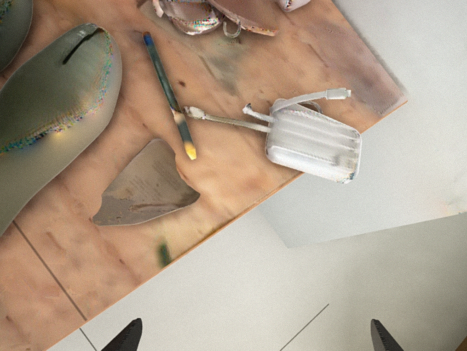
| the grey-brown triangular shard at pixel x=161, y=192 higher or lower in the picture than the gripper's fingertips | higher |
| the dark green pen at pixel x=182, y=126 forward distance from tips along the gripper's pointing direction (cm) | 23 |
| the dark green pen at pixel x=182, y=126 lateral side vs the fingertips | left |
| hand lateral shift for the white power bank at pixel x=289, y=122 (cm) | 2 to the right |
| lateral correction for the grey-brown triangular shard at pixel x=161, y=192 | left |
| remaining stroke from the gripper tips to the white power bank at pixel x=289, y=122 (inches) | 10 |
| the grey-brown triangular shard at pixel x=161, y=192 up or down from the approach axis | down |
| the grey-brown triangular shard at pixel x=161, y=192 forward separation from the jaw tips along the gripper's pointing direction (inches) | 8 |
